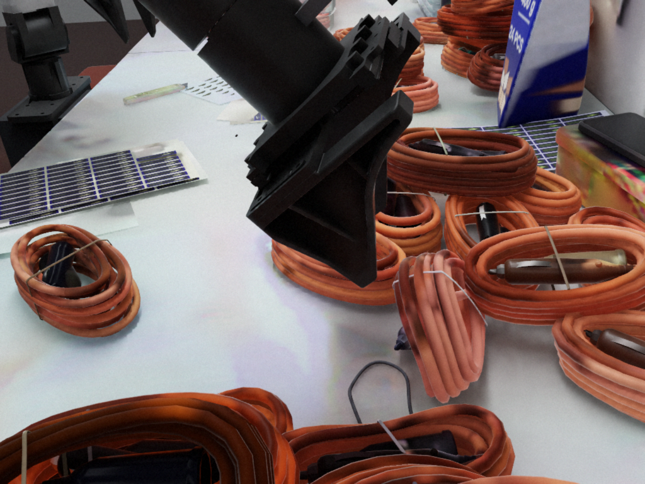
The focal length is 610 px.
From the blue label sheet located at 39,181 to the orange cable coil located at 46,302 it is 31 centimetres.
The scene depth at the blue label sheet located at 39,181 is 75 centimetres.
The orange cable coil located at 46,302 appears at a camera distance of 50 centimetres.
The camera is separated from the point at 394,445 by 37 centimetres.
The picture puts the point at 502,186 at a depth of 58 centimetres.
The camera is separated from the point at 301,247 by 33 centimetres.
